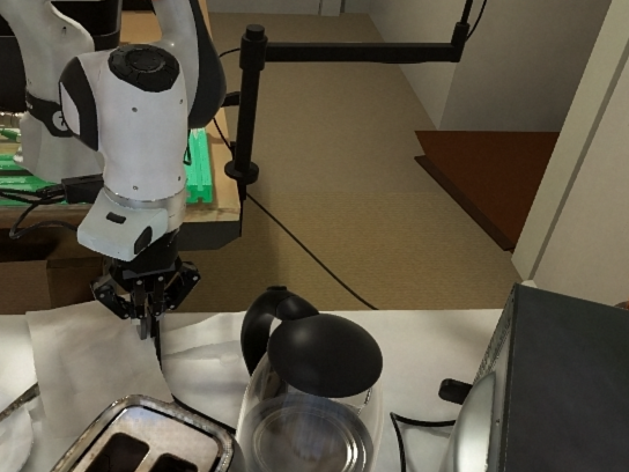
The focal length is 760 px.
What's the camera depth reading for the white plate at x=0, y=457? Approximately 81.9 centimetres.
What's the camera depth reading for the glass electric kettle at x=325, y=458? Approximately 74.3 centimetres.
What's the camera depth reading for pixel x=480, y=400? Approximately 80.6 centimetres.
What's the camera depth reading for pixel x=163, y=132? Approximately 71.7 centimetres.
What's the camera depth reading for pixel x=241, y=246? Approximately 243.6 centimetres.
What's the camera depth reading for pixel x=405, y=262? Approximately 248.6 centimetres.
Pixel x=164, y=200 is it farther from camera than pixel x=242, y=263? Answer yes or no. No
